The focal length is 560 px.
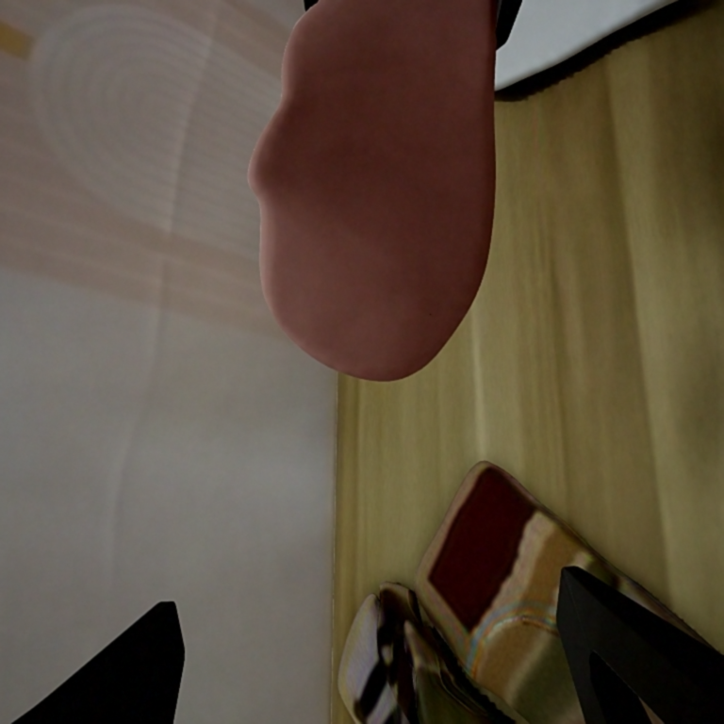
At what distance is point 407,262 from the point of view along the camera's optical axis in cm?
13.3

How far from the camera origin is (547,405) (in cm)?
26.0

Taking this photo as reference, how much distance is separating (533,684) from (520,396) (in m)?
0.125

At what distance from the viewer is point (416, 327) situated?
0.136 m

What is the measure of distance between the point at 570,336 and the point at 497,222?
8.2cm

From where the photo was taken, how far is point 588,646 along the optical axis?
9.4 cm

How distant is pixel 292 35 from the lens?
0.129m

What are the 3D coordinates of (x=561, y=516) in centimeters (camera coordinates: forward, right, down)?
(24.5, 8.8, 6.8)

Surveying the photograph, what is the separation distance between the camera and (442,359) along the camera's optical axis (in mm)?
319

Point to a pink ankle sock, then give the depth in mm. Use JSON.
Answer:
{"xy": [370, 279], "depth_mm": 131}

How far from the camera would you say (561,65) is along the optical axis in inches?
11.25

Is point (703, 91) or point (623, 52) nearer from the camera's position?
point (703, 91)

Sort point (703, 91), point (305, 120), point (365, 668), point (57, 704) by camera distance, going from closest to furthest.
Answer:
point (57, 704), point (305, 120), point (703, 91), point (365, 668)

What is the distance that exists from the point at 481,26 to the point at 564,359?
157 millimetres

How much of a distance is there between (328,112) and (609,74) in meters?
0.201

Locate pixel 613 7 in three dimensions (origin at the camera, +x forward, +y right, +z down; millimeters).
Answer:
(247, 111, -157)

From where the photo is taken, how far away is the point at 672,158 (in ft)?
0.760

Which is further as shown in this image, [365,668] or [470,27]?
[365,668]
